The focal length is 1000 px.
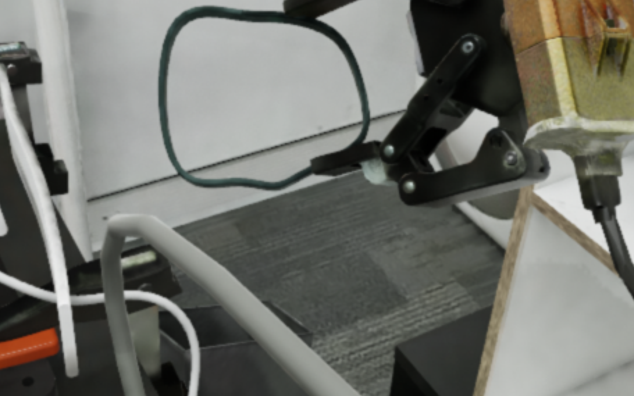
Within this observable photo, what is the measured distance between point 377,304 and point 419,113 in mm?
1383

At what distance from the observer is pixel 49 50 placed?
119.3 centimetres

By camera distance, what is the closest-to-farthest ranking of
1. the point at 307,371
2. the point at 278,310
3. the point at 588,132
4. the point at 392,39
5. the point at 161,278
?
the point at 307,371, the point at 588,132, the point at 161,278, the point at 278,310, the point at 392,39

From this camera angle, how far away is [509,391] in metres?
0.95

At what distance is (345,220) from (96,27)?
23.94 inches

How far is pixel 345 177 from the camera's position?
2071mm

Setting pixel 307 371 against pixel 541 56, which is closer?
pixel 307 371

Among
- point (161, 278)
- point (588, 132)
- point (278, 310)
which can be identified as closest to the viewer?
point (588, 132)

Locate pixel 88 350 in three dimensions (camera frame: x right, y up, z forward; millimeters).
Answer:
(-117, -78, 507)

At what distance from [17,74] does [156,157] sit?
4.391 feet

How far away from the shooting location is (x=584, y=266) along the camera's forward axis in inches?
35.03

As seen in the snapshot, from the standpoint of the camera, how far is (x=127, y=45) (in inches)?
70.16

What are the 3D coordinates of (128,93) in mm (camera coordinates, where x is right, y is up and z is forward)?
(-352, 195, 1847)

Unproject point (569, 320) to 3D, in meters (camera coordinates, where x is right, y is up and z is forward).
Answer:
(0.228, -0.110, 0.933)

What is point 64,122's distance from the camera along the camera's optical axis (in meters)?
1.26

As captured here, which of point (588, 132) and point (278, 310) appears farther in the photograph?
point (278, 310)

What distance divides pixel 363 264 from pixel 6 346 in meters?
1.42

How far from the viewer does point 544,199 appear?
2.531ft

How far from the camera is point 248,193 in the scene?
200.2cm

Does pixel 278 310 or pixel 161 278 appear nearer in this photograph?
pixel 161 278

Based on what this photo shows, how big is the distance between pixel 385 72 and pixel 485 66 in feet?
5.72

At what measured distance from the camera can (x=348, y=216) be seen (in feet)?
6.48

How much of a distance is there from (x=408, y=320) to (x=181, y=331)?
493 mm
